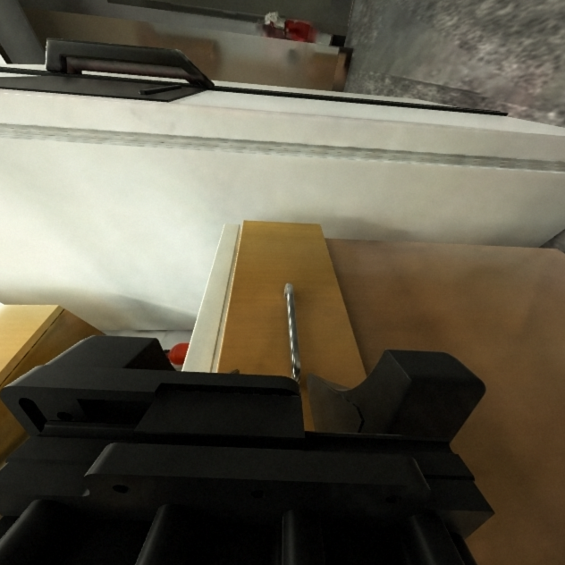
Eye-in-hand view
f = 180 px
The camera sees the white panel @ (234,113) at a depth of 282 millimeters.
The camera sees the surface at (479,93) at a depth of 688 millimeters.
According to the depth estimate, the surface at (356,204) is 401 millimeters from the camera.
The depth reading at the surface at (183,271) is 541 millimeters.
